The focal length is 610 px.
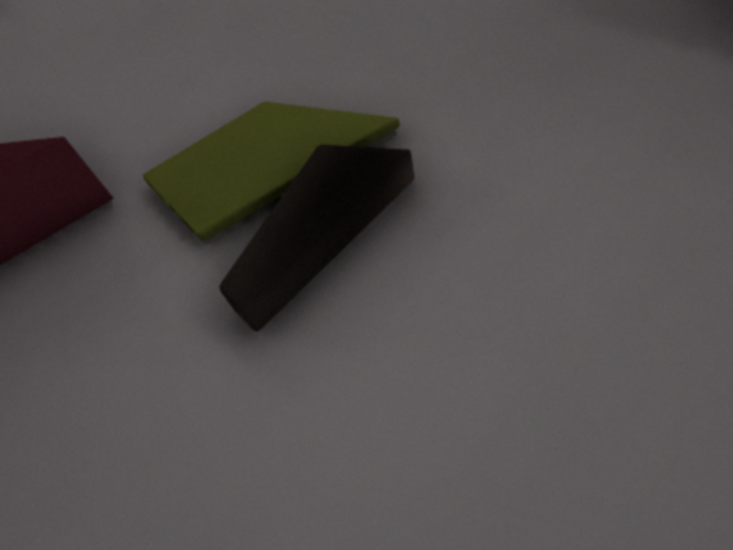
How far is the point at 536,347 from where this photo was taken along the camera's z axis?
9.7 cm

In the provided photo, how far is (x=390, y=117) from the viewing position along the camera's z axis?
0.12 metres

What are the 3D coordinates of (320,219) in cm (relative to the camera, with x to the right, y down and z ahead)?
(-0.8, -1.0, 10.8)

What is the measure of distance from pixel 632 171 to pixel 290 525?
0.276 ft

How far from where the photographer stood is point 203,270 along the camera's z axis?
0.12m

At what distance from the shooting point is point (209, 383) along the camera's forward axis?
0.340 feet

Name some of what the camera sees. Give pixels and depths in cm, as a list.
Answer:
- small dark block (290,249): 10.5 cm

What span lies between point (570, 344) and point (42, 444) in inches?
3.48

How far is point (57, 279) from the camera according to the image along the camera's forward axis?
12.2 centimetres

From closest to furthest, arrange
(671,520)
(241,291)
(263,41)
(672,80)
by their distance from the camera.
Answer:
(671,520) < (241,291) < (672,80) < (263,41)

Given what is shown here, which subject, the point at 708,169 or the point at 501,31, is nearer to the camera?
the point at 708,169

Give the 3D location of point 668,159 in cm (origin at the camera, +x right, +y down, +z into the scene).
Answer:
(5.5, -2.1, 11.2)

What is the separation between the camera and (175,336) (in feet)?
0.36

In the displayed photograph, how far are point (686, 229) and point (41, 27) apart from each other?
0.574 feet

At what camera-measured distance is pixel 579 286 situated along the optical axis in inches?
4.00

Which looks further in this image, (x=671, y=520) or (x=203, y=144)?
(x=203, y=144)

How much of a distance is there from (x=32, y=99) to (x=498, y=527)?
0.15m

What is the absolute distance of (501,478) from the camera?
0.287 feet
